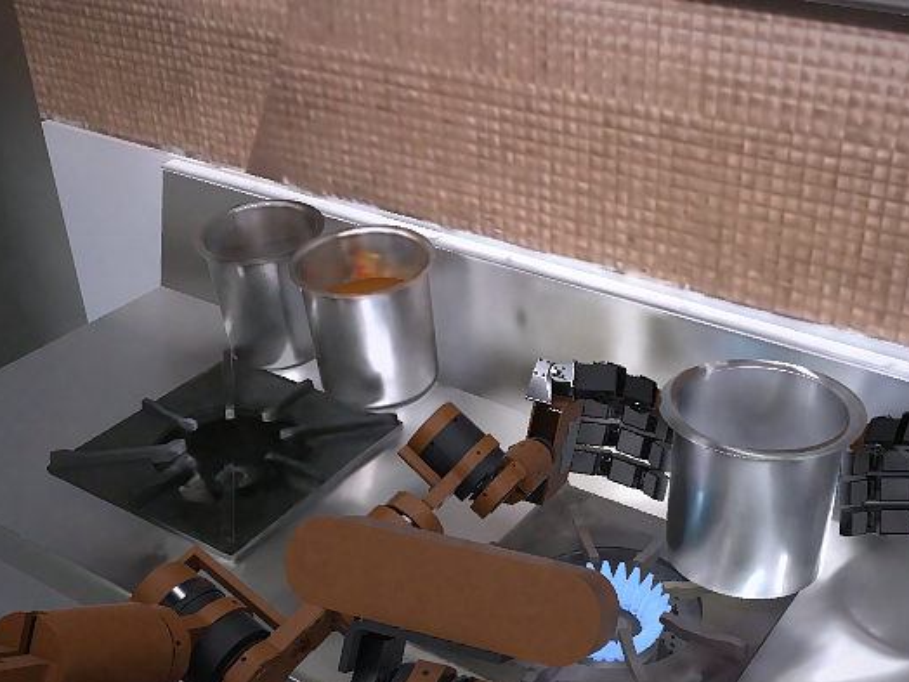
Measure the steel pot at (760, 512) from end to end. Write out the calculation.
Physical size: about 27.8 cm
Edge pixels: (762, 359), (762, 598)
Apparent size = 598 - 359 = 239 px
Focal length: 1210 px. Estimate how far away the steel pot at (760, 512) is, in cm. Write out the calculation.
Depth = focal length * physical size / apparent size = 1210 * 27.8 / 239 = 140.7 cm
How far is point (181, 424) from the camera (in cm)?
181.9
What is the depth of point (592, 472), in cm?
151.1
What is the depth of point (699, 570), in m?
1.405
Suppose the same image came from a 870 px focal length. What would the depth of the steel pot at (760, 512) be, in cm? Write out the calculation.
Depth = focal length * physical size / apparent size = 870 * 27.8 / 239 = 101.2 cm
